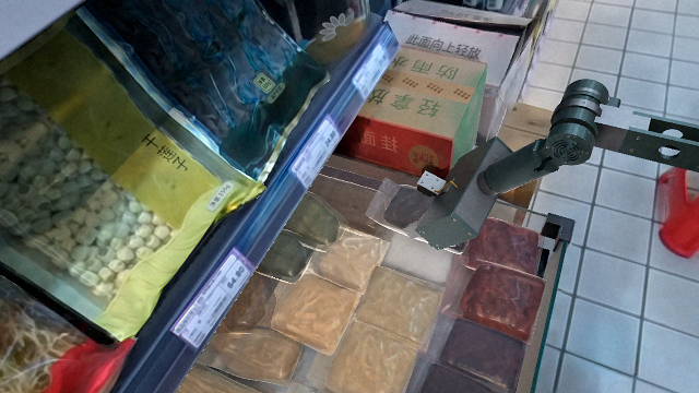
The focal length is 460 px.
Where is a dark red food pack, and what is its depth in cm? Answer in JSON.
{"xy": [497, 305], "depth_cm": 70.9}
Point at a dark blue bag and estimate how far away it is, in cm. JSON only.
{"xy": [218, 75], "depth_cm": 46.9}
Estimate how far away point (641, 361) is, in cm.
142.0
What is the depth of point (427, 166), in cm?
89.3
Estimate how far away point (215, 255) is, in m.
0.459
